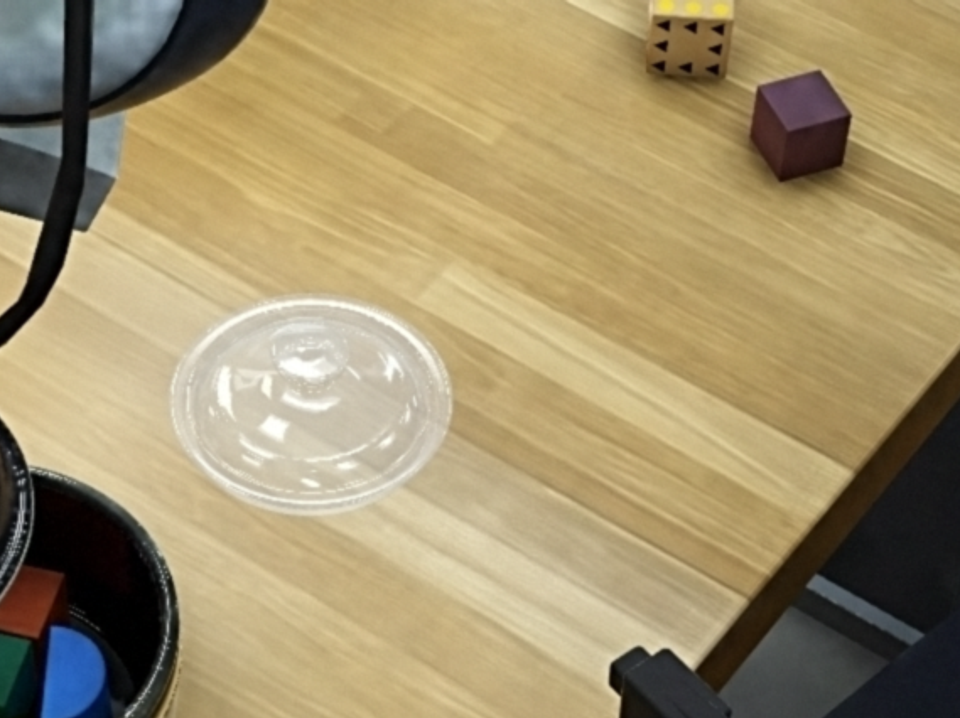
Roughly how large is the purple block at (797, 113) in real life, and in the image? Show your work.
True span ≈ 3.5 cm
Edges: (788, 77), (813, 173)
Span in pixels = √((813 − 788)² + (173 − 77)²) = 99 px
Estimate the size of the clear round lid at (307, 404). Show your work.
True span ≈ 9.3 cm
Edges: (169, 404), (452, 404)
Span in pixels = 452 − 169 = 283 px
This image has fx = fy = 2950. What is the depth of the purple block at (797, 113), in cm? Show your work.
Distance from the camera = focal length × true span / span in pixels = 2950 × 3.5 / 99 = 104.3 cm
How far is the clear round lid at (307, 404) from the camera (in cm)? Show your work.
Distance from the camera = focal length × true span / span in pixels = 2950 × 9.3 / 283 = 96.9 cm
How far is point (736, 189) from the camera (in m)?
1.054
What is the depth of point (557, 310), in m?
1.013
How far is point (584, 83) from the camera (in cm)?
108.9
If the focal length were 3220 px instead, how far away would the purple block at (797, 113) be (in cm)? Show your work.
Distance from the camera = focal length × true span / span in pixels = 3220 × 3.5 / 99 = 113.8 cm
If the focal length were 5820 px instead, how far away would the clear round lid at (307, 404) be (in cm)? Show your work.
Distance from the camera = focal length × true span / span in pixels = 5820 × 9.3 / 283 = 191.3 cm
